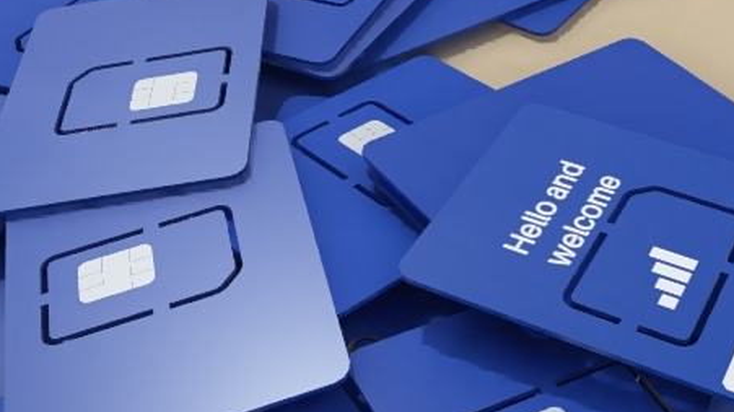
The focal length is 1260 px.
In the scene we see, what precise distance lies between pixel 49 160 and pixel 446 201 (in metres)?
0.065

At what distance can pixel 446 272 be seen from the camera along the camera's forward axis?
0.540 ft

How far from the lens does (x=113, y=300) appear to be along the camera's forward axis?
17.6cm

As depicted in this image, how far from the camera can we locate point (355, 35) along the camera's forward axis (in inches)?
8.68

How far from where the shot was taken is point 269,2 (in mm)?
230

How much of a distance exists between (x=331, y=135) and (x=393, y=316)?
3.8cm

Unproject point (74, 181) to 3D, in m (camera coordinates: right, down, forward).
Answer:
(-0.044, -0.004, 0.195)

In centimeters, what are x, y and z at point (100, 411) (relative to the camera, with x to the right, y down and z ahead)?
(-3.3, 2.5, 16.2)

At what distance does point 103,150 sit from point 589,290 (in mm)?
82

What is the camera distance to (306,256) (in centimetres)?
17.5

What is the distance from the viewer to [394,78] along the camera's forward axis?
8.47 inches

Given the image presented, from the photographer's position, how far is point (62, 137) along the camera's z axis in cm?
20.4

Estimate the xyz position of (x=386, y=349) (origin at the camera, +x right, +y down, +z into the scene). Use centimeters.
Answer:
(0.3, 1.9, 16.6)

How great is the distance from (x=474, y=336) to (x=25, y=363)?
5.9 centimetres

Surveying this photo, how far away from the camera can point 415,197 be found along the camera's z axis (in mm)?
179

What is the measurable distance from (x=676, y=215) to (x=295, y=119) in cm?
6.7

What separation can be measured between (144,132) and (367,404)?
62 millimetres

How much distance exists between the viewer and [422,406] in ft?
0.520
